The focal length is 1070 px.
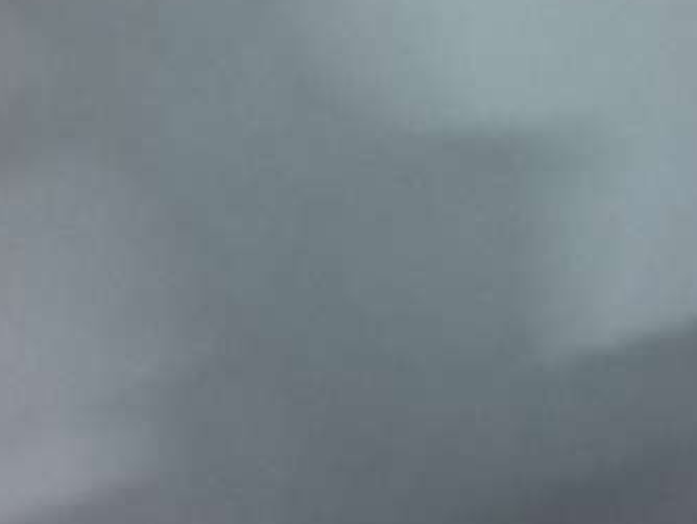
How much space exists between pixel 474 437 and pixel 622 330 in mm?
36

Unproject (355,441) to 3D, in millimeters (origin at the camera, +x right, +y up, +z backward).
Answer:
(1, -28, -166)

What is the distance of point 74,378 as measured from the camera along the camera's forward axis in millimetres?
139

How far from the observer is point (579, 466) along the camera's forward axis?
0.195m

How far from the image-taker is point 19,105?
0.128 metres

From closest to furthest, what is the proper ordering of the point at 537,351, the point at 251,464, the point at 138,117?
1. the point at 138,117
2. the point at 251,464
3. the point at 537,351

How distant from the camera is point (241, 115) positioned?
14.4 centimetres

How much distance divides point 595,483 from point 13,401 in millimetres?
110

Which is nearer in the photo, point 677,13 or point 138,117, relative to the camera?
point 138,117

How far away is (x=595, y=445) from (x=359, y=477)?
5.1 centimetres

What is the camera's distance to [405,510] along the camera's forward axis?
17.4 cm

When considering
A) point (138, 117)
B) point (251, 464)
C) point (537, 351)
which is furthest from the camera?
point (537, 351)

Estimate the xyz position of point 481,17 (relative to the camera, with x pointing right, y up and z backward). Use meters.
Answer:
(0.020, 0.037, -0.162)

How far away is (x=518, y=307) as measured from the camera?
17.9 centimetres

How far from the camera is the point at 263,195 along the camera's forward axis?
148 mm

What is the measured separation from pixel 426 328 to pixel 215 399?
3.7 cm

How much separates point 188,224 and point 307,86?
25 millimetres

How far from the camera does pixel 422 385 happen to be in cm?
17.1

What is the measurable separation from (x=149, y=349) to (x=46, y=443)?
0.058 ft

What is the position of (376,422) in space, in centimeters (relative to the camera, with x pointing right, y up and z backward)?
(0.4, -2.5, -16.7)

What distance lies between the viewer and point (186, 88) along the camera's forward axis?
0.139m

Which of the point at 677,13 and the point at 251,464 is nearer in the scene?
the point at 251,464

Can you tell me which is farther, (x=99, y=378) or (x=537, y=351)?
(x=537, y=351)
